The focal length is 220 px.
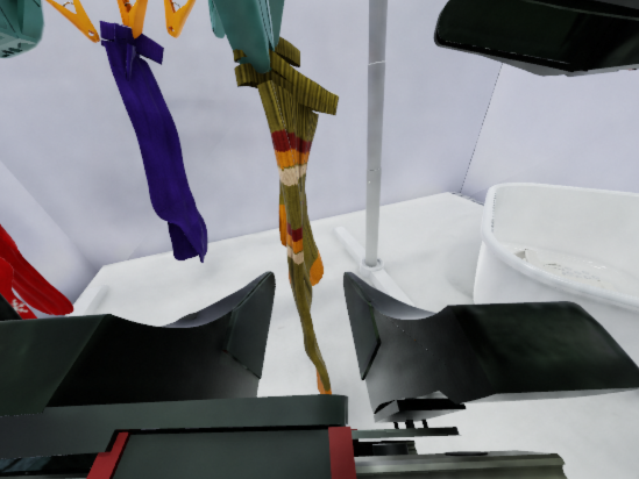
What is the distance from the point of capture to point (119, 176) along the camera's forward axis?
48.1 cm

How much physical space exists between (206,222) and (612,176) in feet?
3.245

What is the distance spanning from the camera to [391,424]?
24.3 centimetres

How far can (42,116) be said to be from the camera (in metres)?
0.400

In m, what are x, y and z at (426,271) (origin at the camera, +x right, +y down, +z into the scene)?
(0.225, 0.071, 0.462)

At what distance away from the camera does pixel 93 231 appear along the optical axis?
513 mm

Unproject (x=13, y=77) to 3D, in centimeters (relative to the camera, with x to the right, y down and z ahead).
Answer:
(-52.0, -27.2, 36.9)

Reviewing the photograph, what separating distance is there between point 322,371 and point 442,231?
21.23 inches

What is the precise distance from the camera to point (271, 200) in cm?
63.0

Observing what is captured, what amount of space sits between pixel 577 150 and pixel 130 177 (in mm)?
1070

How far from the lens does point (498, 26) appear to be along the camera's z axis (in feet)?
0.347

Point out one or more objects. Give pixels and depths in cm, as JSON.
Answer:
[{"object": "purple sock", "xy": [133, 93], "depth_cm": 31.4}, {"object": "olive striped sock", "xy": [285, 105], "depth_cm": 11.1}, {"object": "hanger stand", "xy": [378, 2], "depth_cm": 25.1}]

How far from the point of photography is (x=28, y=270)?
23.3 cm

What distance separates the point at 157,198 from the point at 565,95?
940 millimetres

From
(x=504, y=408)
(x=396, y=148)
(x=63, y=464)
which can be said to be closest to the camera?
(x=63, y=464)

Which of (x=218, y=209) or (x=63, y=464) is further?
(x=218, y=209)

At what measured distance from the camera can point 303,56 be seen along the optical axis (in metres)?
0.498

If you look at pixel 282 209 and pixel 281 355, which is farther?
pixel 281 355
